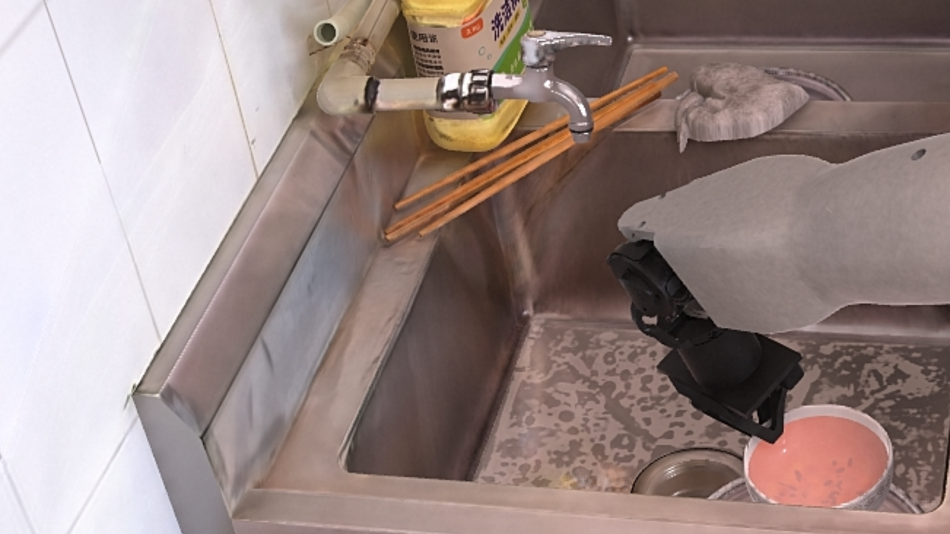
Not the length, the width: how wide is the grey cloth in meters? 0.11 meters
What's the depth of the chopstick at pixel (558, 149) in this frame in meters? 1.69 meters
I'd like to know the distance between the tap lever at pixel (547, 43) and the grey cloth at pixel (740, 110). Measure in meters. 0.26 meters
